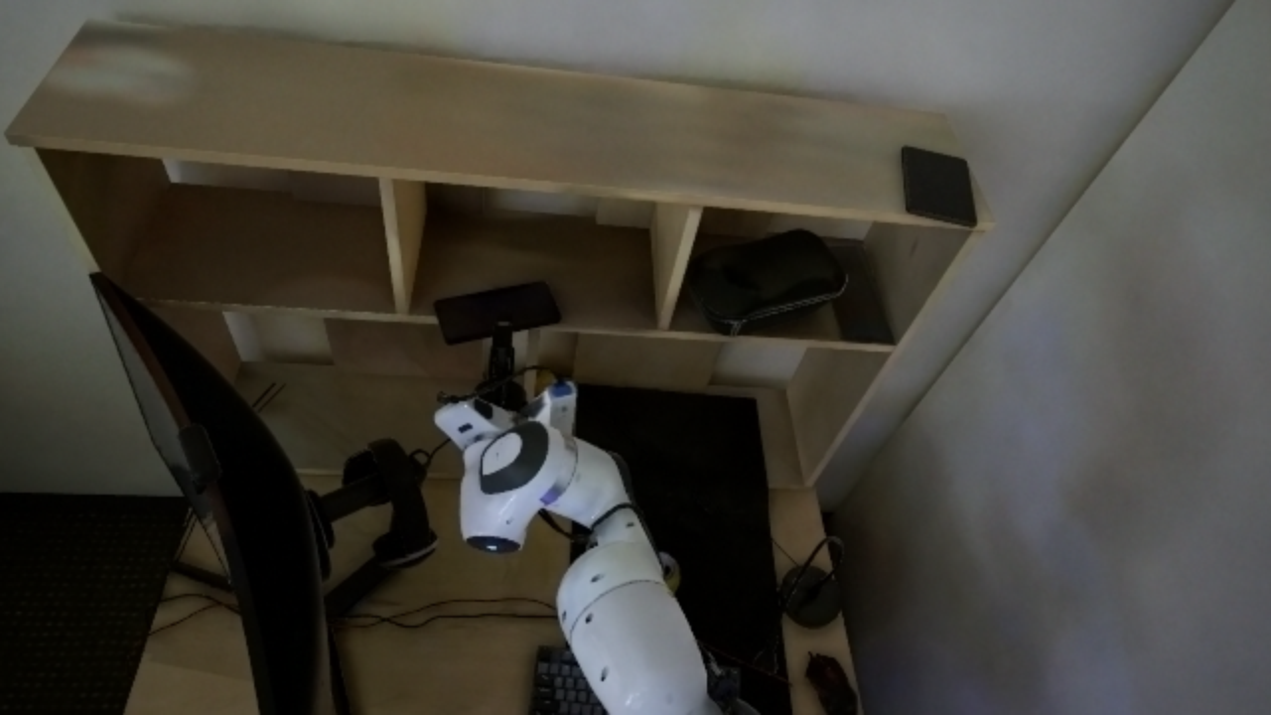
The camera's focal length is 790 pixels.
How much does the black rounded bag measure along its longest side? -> 24 centimetres
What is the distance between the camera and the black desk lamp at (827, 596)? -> 150 centimetres
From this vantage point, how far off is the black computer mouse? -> 141 centimetres
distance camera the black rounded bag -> 116 centimetres
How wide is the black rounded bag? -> 14 centimetres
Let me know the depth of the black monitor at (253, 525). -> 89 centimetres
